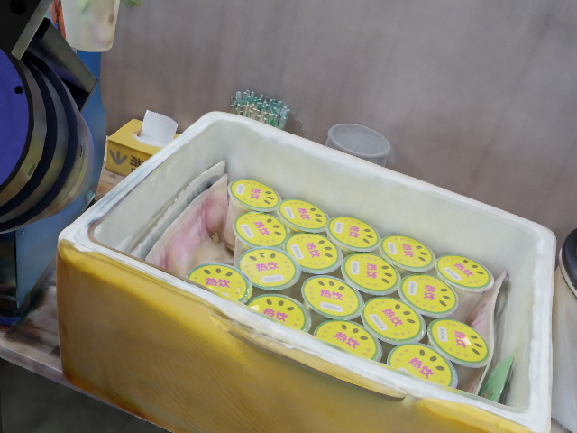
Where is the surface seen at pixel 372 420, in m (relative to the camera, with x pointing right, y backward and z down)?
(0.093, -0.715, 0.226)

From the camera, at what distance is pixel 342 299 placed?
0.920 m

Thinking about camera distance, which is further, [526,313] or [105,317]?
[526,313]

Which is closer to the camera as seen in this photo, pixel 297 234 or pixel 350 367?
pixel 350 367

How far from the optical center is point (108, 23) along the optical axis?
78.1 centimetres

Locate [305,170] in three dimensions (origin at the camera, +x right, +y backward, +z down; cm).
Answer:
(2.8, -107.3, -7.7)

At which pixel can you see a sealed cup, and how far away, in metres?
[456,345], 0.882 metres

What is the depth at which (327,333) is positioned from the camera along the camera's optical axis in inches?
33.78

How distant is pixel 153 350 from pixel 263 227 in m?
0.303

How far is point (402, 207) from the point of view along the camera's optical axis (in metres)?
1.043

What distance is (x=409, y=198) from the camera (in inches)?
40.60

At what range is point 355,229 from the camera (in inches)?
41.39

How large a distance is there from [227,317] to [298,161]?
1.374 feet

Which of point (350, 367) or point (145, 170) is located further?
point (145, 170)

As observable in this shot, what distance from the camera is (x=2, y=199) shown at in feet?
0.971

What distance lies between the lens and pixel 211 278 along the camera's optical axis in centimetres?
89.3

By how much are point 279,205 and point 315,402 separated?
0.406 metres

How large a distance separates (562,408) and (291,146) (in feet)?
1.936
